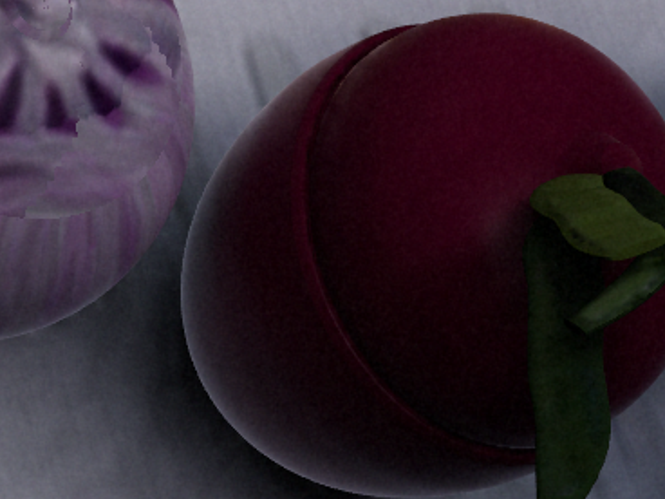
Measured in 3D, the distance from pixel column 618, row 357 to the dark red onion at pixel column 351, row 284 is 31 mm.
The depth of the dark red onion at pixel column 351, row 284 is 328 mm.
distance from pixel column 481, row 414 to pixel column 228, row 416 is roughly 39 mm
